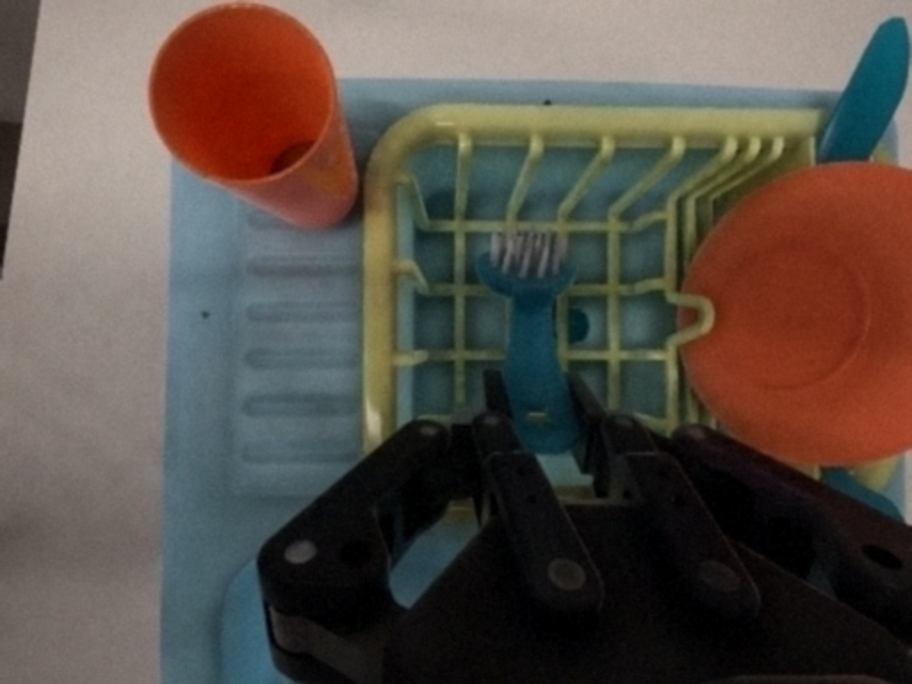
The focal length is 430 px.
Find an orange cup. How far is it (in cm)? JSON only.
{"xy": [275, 95], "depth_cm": 12.3}
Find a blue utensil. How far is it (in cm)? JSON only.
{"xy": [861, 111], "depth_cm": 13.9}
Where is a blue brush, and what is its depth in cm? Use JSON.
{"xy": [535, 382], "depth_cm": 16.2}
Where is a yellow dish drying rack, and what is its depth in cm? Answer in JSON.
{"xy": [784, 127], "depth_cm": 14.9}
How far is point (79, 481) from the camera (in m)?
0.245
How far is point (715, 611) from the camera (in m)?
0.066
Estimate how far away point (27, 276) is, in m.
0.247
